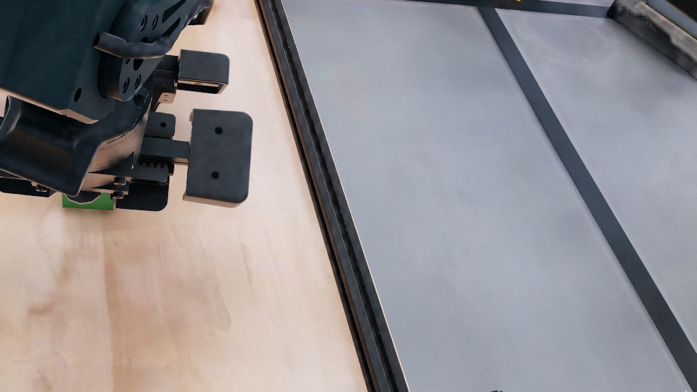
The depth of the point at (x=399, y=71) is 212.5 cm.
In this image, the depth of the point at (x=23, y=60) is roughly 20.3 cm.
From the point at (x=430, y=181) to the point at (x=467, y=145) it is 19.8 cm.
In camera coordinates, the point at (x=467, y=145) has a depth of 199.5 cm.
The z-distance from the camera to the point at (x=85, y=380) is 44.1 cm.
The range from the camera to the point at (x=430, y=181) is 186.6 cm.
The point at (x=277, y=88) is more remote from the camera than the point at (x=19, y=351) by 21.4 cm.
